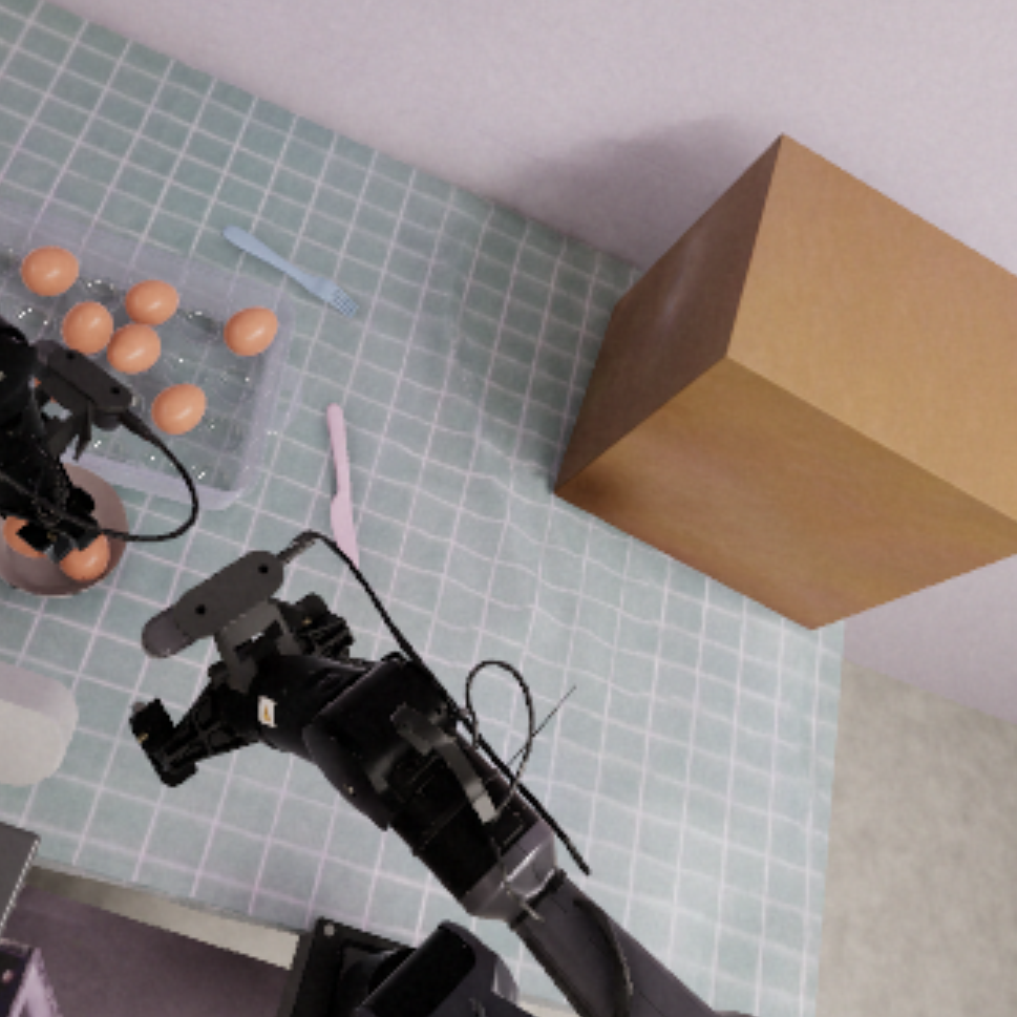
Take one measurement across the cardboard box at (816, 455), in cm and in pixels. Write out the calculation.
Actual size ≈ 39.9 cm
Edges: (743, 594), (938, 227)
Apparent size = sqrt((938 - 743)^2 + (594 - 227)^2) = 416 px
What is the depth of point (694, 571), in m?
1.106
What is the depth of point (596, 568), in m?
1.066
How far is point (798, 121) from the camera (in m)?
1.009
